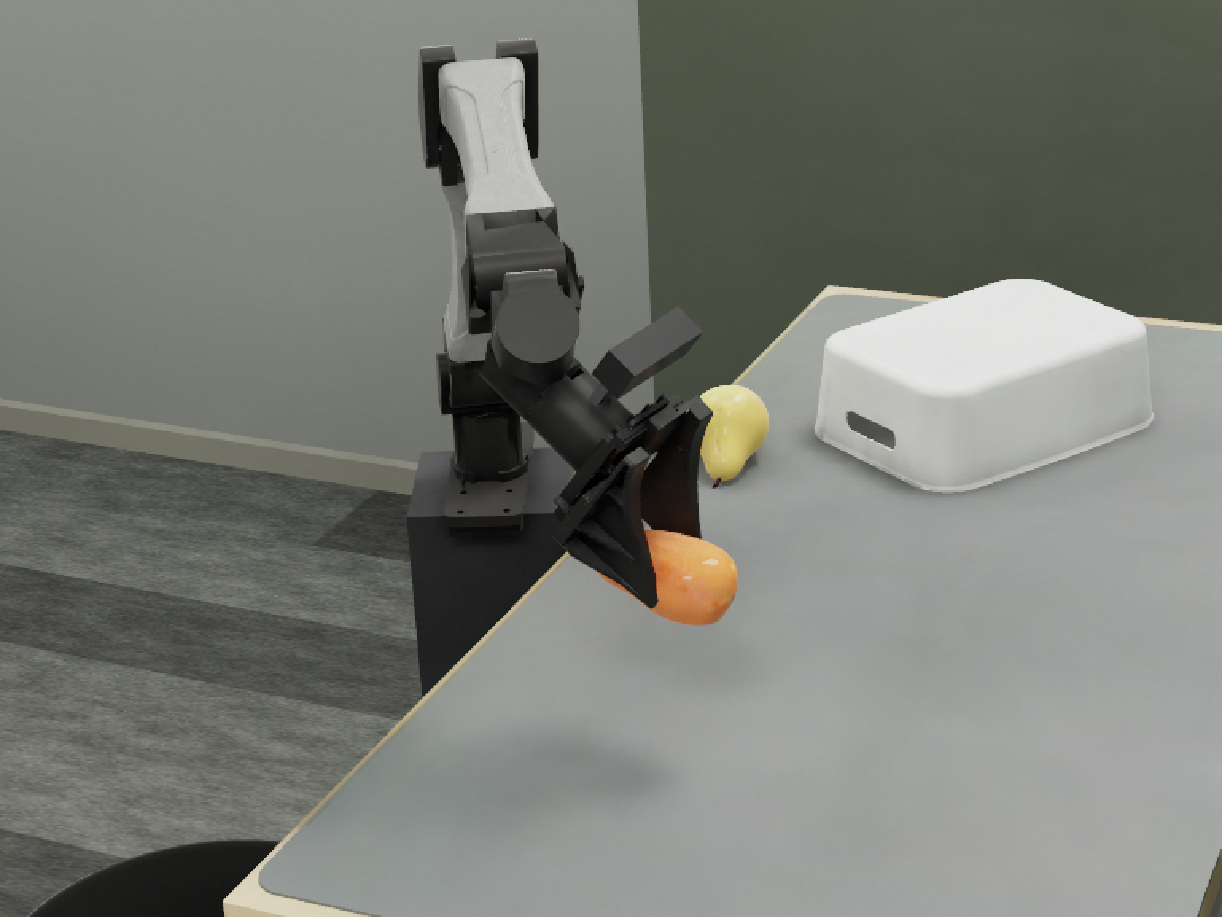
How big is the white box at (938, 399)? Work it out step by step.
Physical span ~ 30.9 cm
Edges: (818, 436), (1147, 335)
Span in pixels = sqrt((1147 - 818)**2 + (436 - 335)**2) = 344 px
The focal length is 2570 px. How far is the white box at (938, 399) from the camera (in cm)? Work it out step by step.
Distance = focal length * physical span / span in pixels = 2570 * 30.9 / 344 = 230.9 cm
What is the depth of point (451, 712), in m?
1.932
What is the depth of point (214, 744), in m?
3.458
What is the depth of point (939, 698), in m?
1.918
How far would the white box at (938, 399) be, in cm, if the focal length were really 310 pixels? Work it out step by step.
Distance = focal length * physical span / span in pixels = 310 * 30.9 / 344 = 27.8 cm
